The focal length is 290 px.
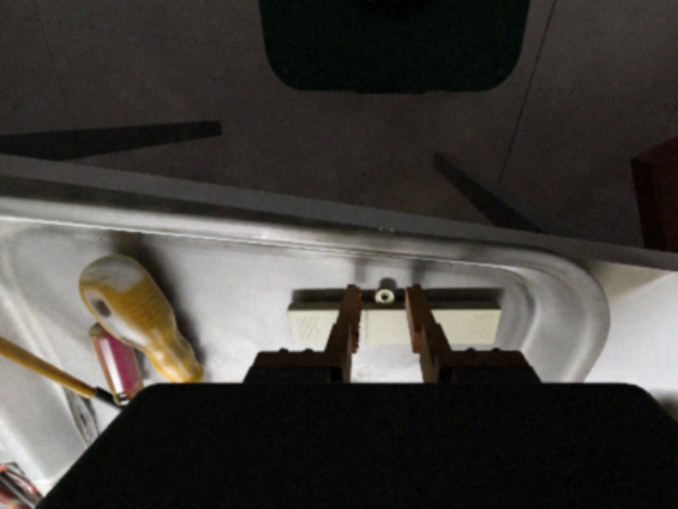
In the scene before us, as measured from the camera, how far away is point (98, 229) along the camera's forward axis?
159mm

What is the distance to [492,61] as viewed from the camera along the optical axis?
0.53m

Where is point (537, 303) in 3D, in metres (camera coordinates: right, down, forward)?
(0.111, 0.027, 0.145)

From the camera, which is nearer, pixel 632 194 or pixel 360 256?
pixel 360 256

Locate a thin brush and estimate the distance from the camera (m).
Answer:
[38,366], 0.179 m

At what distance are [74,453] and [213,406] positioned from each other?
0.845 ft

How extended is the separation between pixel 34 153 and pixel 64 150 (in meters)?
0.04

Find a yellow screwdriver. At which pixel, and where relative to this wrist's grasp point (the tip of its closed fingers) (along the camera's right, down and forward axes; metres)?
(139,297), offset (-0.117, -0.001, 0.002)

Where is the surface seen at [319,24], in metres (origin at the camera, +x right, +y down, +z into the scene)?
(-0.026, -0.434, 0.556)

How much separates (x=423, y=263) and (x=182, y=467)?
0.388ft

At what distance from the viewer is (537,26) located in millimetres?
673

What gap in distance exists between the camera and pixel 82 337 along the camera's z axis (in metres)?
0.20

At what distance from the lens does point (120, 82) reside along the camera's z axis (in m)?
0.89

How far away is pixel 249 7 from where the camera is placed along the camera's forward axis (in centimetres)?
76.0

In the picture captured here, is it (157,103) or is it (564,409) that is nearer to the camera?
(564,409)

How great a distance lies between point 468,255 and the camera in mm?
114

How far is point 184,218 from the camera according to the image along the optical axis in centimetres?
12.3

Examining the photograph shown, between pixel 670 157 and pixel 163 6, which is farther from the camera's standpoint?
pixel 163 6

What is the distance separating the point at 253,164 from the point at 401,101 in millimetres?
483
